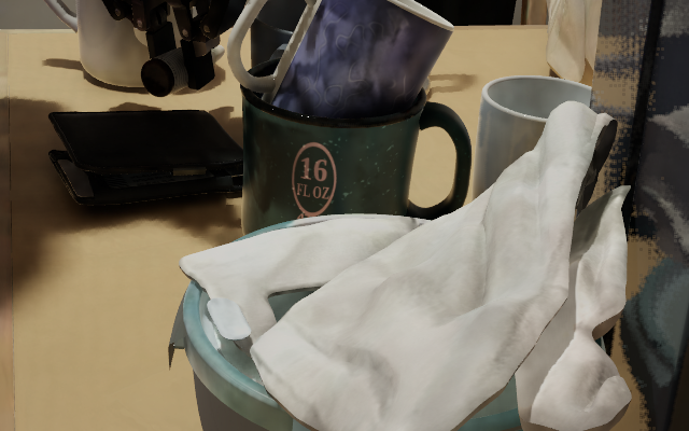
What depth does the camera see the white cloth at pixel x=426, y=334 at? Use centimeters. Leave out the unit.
37.8
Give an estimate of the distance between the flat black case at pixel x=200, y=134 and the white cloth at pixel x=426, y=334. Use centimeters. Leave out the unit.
40.3
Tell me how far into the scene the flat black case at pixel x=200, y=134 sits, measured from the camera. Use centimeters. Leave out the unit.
75.4
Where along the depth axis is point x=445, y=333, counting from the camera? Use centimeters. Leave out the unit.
37.0
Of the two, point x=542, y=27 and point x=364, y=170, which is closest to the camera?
point x=364, y=170
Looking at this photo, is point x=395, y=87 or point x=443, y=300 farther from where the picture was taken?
point x=395, y=87
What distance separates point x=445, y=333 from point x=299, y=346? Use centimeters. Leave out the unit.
6.8
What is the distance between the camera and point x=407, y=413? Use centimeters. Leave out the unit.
34.1
